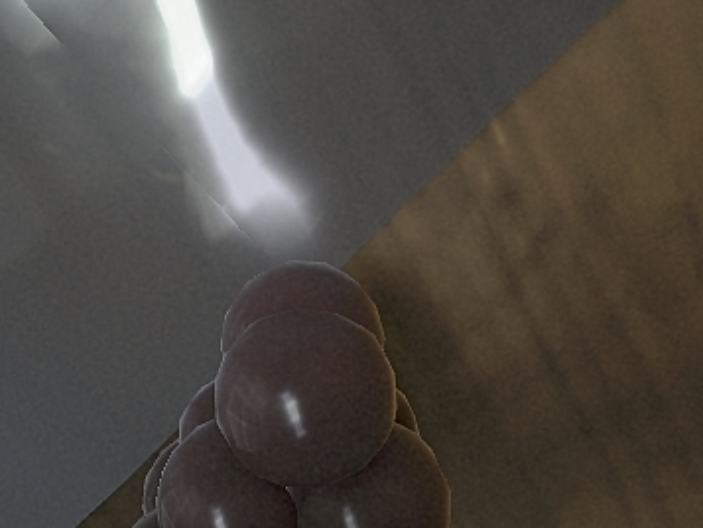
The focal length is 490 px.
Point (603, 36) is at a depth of 8.2 centimeters.
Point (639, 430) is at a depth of 10.4 centimeters.
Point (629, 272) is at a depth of 9.4 centimeters.
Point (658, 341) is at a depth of 9.8 centimeters.
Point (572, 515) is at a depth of 10.9 centimeters.
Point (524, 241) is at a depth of 9.0 centimeters.
